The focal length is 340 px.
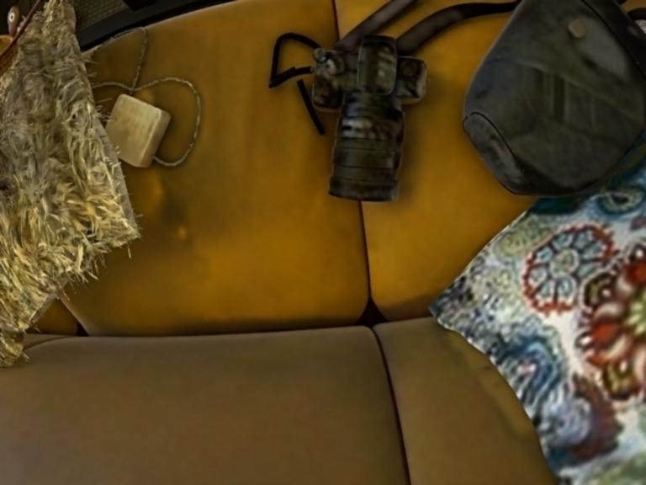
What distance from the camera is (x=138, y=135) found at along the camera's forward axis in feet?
1.216

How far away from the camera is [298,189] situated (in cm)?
42.2

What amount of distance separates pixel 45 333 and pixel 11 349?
0.284 meters

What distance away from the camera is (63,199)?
0.258 m

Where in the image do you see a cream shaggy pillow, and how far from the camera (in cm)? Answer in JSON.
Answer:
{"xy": [77, 180], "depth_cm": 26.3}

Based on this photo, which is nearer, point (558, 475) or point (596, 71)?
point (558, 475)

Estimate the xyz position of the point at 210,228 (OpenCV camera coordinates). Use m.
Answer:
(-0.147, -0.018, 0.422)

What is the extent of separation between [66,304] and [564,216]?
785 millimetres

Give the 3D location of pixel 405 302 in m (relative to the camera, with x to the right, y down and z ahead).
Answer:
(0.126, 0.092, 0.500)

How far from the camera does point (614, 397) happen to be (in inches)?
5.79

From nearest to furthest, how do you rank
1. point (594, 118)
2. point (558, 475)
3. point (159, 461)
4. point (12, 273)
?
point (558, 475) → point (159, 461) → point (594, 118) → point (12, 273)

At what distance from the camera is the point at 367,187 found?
13.87 inches

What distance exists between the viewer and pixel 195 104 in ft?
1.284

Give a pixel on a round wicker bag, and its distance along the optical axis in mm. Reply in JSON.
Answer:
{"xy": [5, 55], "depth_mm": 205}

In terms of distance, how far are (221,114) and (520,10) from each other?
37.7cm

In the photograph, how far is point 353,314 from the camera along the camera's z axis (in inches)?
20.92

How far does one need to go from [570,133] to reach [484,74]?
0.351 feet

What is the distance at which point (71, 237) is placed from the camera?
0.267m

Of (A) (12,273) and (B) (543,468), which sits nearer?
(B) (543,468)
